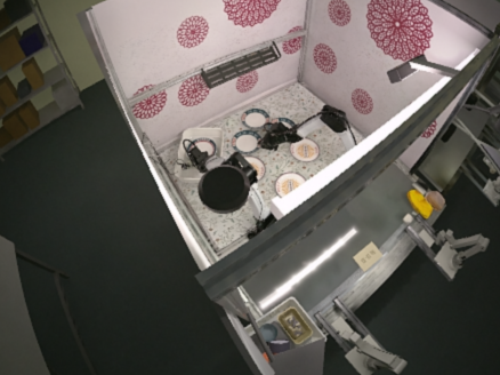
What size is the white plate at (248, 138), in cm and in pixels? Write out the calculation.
Actual size ≈ 15.0 cm
Opposite edges: (232, 142), (257, 142)
Size in pixels = 257 − 232 = 25 px
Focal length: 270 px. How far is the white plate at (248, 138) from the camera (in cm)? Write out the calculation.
Distance from the camera = focal length × actual size ÷ size in pixels = 270 × 15.0 ÷ 25 = 162.0 cm
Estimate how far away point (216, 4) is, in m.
1.12
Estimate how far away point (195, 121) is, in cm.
162.8
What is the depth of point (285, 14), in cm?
141.8
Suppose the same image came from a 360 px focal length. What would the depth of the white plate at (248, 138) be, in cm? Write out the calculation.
Distance from the camera = focal length × actual size ÷ size in pixels = 360 × 15.0 ÷ 25 = 216.0 cm
